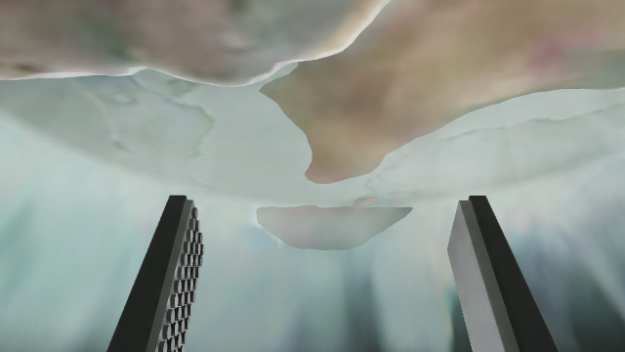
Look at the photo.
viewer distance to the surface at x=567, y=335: 17.3 cm
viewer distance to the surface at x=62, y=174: 16.6 cm
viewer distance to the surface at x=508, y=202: 18.8 cm
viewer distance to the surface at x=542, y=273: 18.0 cm
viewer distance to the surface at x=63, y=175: 16.7 cm
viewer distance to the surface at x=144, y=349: 11.0 cm
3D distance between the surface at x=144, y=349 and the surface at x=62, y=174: 7.9 cm
